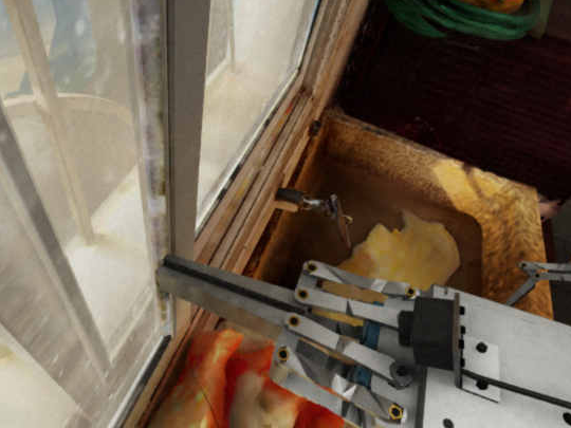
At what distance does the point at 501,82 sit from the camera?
103.3 centimetres

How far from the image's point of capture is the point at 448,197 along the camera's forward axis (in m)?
0.973

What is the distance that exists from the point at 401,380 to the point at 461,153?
1.150 m

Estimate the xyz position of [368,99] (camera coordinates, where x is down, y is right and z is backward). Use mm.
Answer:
(-340, 241, -1171)

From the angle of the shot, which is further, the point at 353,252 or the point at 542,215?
the point at 542,215

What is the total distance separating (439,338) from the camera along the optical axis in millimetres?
169

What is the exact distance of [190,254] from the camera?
270 mm

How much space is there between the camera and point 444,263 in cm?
85.1

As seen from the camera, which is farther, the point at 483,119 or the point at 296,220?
the point at 483,119

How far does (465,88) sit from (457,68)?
0.205 ft

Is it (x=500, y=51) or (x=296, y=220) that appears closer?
(x=296, y=220)

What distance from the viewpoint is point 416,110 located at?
1.152 meters

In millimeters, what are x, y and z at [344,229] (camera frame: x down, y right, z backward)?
(25, 92, -640)

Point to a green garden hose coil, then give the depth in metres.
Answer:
[478,23], 0.822 metres

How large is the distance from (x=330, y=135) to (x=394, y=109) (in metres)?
0.324

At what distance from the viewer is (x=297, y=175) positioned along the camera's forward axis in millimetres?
785

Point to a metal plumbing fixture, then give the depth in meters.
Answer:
(284, 196), 0.638 meters

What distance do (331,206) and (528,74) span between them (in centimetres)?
71.0

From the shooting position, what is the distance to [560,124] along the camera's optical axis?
3.490 ft
